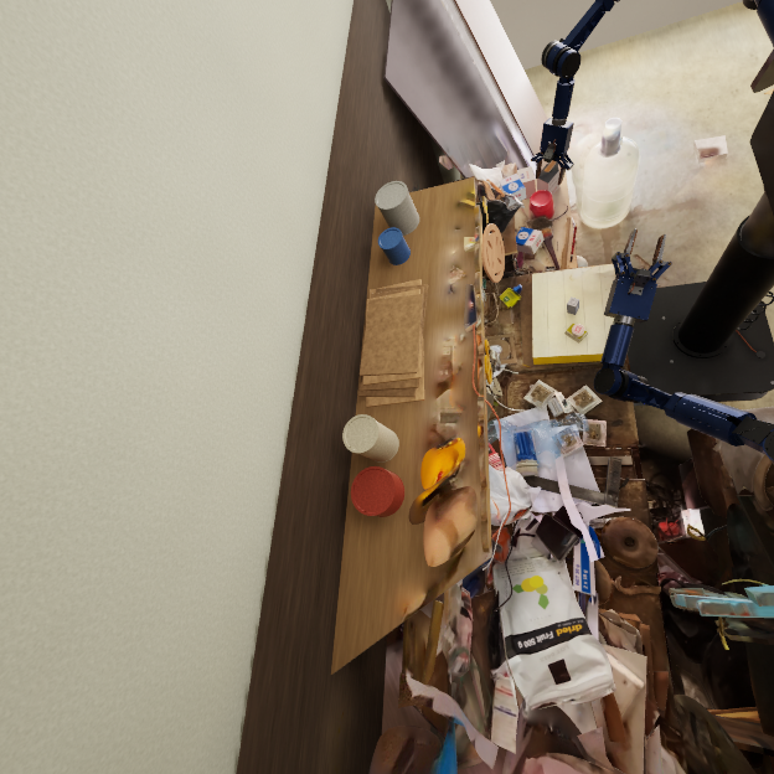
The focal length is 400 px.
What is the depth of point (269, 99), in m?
0.754
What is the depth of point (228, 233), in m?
0.628
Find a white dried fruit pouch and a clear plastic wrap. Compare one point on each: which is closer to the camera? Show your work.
White dried fruit pouch: pixel (542, 600), depth ≈ 94.3 cm
Clear plastic wrap: pixel (547, 439), depth ≈ 109.4 cm
Depths: 94.3 < 109.4
Closer: white dried fruit pouch
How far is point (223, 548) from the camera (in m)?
0.575
